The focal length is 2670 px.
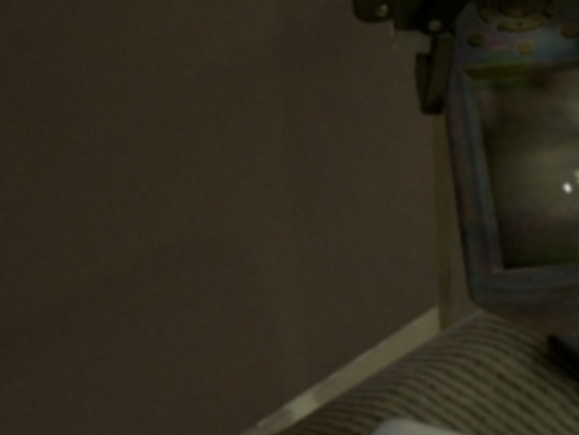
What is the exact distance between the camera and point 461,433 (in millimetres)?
933

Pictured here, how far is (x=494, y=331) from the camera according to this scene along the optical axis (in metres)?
1.02

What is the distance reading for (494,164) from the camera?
841 millimetres

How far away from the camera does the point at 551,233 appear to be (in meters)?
0.82

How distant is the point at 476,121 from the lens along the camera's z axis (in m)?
0.85

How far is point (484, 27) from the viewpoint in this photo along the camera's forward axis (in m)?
0.88

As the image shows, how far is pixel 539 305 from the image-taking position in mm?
802

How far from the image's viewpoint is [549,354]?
99.9 cm

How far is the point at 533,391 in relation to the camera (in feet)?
3.23
